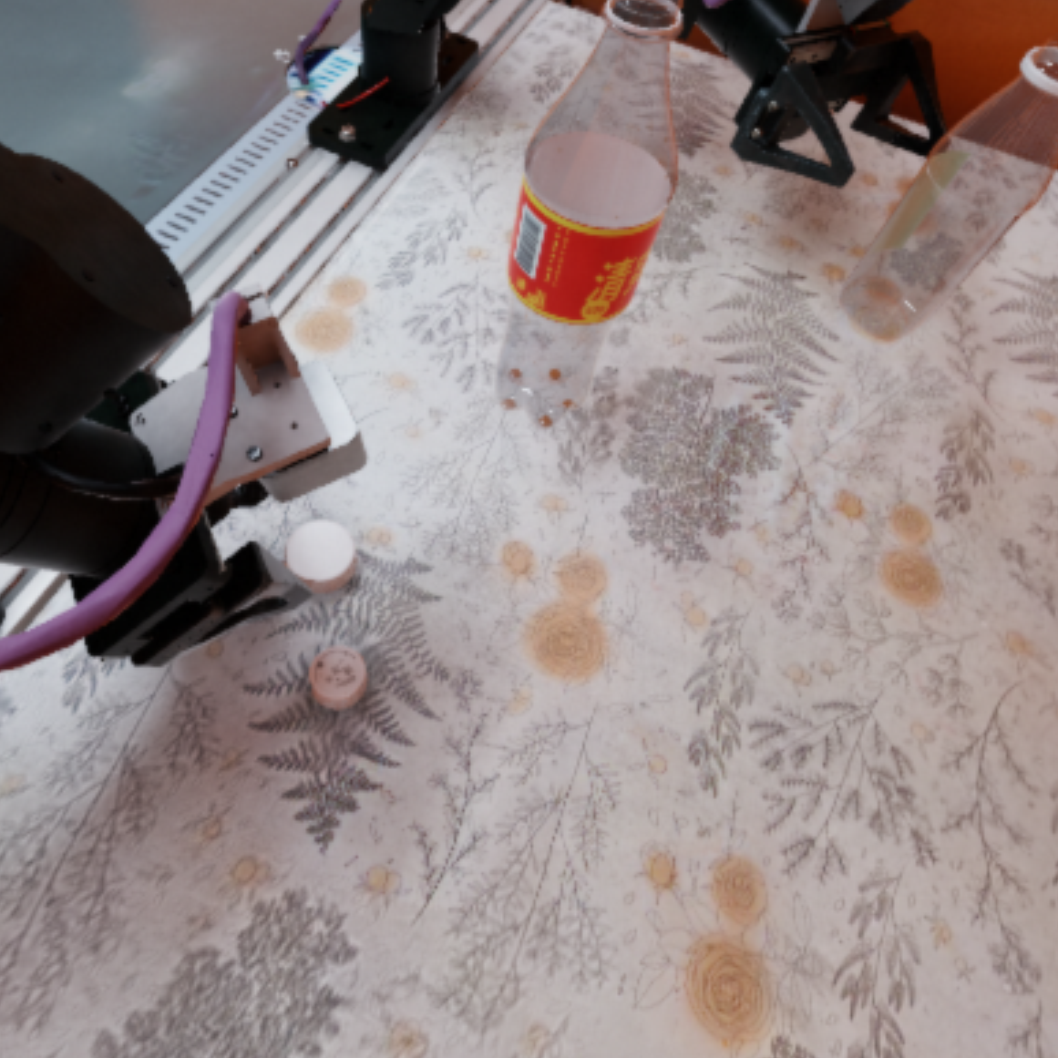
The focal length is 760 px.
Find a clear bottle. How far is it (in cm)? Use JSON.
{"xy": [944, 228], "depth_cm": 48.1}
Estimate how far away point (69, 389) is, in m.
0.20
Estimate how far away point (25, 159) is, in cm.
19.3
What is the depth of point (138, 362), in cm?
20.9
